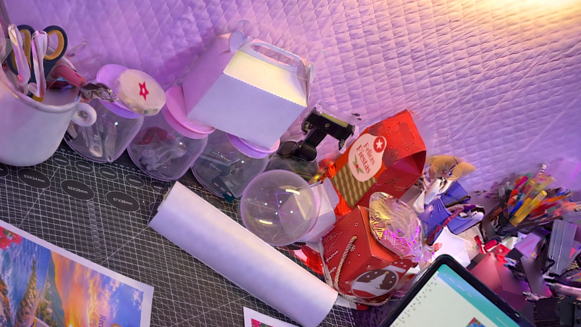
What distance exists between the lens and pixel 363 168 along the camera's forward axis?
2.34 m

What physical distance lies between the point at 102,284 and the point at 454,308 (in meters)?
0.58

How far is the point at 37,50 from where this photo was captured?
6.155 feet

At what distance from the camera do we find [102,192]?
2.11 meters

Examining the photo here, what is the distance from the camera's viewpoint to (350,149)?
2.37 m

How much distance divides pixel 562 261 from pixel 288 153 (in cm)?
58.7

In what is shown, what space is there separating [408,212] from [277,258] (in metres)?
0.27

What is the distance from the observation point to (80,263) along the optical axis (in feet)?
6.34

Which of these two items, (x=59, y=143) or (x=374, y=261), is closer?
(x=59, y=143)

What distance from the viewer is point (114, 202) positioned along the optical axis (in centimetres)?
210.9

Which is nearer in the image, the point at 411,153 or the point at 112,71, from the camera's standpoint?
the point at 112,71

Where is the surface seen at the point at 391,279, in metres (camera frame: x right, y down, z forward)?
(0.158, 0.181, 2.259)

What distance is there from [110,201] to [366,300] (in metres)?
0.46

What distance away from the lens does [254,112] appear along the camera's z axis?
2155 mm

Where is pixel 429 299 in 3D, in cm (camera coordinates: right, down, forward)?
(21.4, 20.9, 221.6)

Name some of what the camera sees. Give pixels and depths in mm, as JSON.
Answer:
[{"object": "white gable box", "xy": [250, 78], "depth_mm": 2116}, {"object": "red gift box", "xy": [354, 277], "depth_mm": 2238}, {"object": "white paper roll", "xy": [269, 272], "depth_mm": 2141}, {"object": "clear plastic packet", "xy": [403, 230], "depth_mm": 2277}, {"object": "clear ball", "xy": [281, 214], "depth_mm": 2168}]

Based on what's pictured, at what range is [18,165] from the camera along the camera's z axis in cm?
201.0

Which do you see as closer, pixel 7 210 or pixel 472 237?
pixel 7 210
